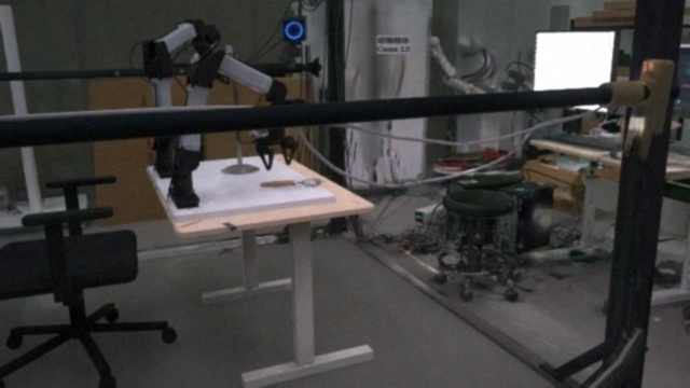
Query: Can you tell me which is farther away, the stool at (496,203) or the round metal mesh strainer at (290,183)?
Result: stool
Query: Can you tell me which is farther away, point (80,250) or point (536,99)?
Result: point (80,250)
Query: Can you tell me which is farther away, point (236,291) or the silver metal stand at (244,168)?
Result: point (236,291)
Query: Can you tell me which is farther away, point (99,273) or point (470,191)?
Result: point (470,191)
